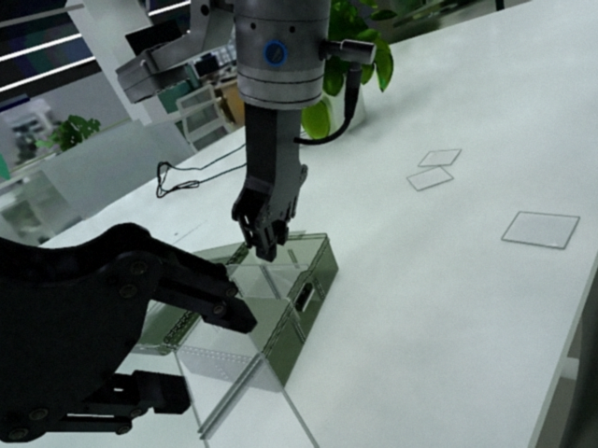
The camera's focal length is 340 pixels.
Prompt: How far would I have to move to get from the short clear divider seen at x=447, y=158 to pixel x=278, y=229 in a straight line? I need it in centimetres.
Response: About 31.5 cm.

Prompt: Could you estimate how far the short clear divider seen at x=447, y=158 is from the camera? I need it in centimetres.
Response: About 50.8 cm.

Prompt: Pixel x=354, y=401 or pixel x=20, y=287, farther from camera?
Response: Pixel x=354, y=401.

